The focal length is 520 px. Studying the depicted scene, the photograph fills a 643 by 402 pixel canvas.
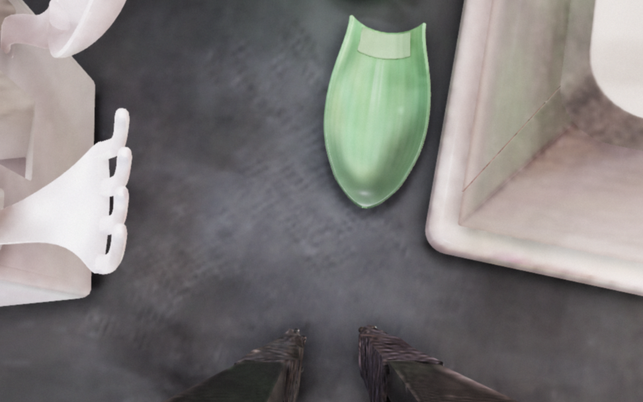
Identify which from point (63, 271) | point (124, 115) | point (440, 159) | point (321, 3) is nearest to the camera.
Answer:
point (124, 115)

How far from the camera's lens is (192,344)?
0.159 m

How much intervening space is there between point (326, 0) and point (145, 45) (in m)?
0.067

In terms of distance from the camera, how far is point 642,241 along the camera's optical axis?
0.425 feet

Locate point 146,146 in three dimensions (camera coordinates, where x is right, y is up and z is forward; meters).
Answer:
(-0.059, 0.018, 0.175)

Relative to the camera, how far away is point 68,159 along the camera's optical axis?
149 mm

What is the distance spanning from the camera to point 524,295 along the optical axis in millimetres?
161

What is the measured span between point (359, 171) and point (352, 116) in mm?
20

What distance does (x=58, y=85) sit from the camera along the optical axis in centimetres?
14.7

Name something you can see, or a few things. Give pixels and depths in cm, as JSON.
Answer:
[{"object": "husk leaf", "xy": [368, 145], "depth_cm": 17.1}, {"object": "toy fork", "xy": [67, 205], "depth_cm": 9.6}, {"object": "pale curved utensil", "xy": [63, 28], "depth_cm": 10.3}]

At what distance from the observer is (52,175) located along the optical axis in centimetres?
13.9

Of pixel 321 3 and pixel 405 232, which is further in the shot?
pixel 321 3

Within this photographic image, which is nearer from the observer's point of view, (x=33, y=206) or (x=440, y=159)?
(x=33, y=206)

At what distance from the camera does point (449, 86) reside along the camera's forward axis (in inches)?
6.88

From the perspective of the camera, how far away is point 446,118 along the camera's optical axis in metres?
0.166

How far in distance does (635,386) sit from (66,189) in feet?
0.531

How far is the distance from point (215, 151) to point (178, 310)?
0.053 m

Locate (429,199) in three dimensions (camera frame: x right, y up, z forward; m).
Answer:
(0.035, 0.000, 0.169)
